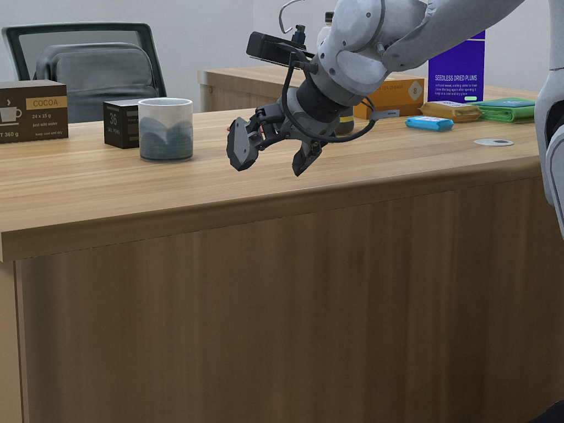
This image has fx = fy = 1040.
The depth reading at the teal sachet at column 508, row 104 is two hundred seventeen centimetres.
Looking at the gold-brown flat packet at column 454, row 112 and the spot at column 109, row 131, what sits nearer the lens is the spot at column 109, row 131.
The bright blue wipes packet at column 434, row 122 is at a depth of two hundred three centimetres.
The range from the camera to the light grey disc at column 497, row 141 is one hundred ninety-two centimetres.
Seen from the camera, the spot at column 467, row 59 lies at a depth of two hundred twenty-nine centimetres.
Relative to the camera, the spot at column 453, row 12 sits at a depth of one hundred eight centimetres.
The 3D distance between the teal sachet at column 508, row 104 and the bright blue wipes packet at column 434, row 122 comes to twenty-three centimetres.
